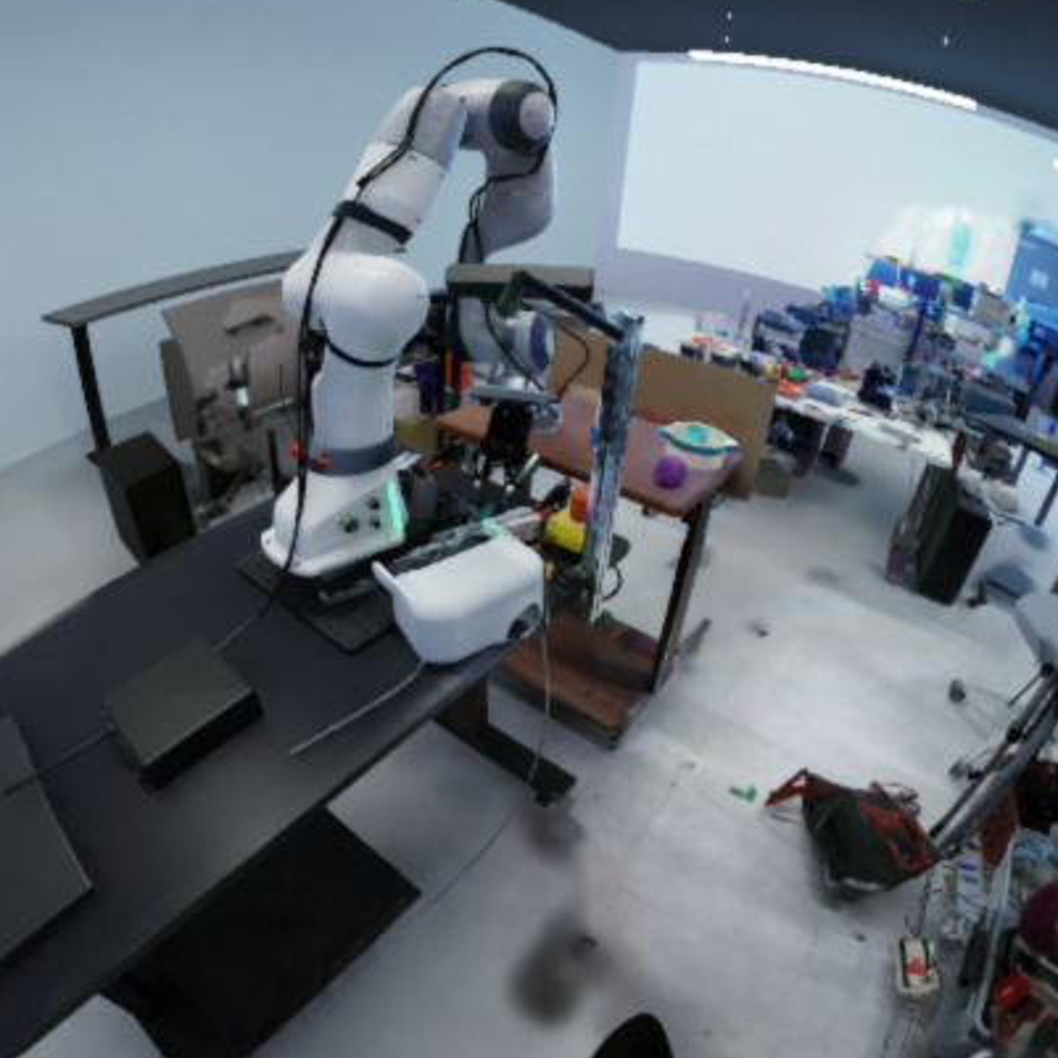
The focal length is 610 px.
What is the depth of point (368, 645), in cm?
77.5
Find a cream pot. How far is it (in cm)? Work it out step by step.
Pixel: (695, 455)
Edge pixels: (660, 427), (722, 458)
Apparent span = √((722 − 660)² + (458 − 427)²) = 69 px
True span ≈ 14.0 cm
Distance = focal length × true span / apparent span = 610 × 14.0 / 69 = 123.8 cm
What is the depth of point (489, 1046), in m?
0.939
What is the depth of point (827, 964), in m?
1.097
